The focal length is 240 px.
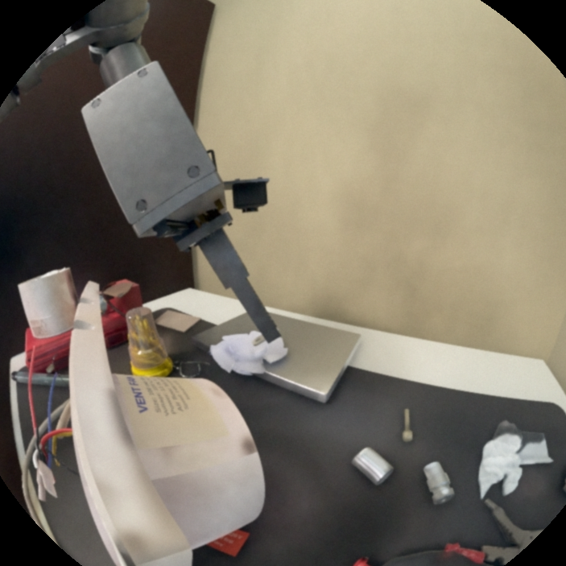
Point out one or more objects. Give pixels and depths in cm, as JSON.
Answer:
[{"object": "white fan housing", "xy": [164, 457], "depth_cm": 6.1}, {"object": "red box", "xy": [132, 295], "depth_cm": 32.8}, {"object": "stepped metal cylinder", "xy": [435, 478], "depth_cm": 10.4}, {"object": "white cylinder", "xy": [53, 314], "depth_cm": 22.8}, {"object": "crumpled white tissue", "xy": [492, 468], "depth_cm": 9.3}]

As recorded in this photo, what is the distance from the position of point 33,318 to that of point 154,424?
0.342m

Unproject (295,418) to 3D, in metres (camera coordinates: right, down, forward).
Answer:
(0.011, 0.128, 0.200)

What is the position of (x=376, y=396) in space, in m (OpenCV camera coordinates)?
(0.100, 0.122, 0.222)

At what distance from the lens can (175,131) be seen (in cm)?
7.8

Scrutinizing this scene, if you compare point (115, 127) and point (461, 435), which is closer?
point (115, 127)

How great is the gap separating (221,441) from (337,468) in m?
0.121

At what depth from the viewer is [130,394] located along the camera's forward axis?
75 mm

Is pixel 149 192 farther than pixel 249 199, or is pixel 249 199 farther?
pixel 249 199

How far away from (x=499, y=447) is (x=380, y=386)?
15.3 centimetres

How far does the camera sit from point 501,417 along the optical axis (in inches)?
5.84

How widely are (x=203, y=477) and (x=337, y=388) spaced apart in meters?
0.203

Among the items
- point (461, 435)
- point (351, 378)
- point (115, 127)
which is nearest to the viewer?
point (115, 127)

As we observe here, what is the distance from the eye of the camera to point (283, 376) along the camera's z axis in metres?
0.236

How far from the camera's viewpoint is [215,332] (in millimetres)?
333

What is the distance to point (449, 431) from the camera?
156mm

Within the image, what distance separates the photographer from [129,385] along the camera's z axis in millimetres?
81

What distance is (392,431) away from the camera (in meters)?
0.173
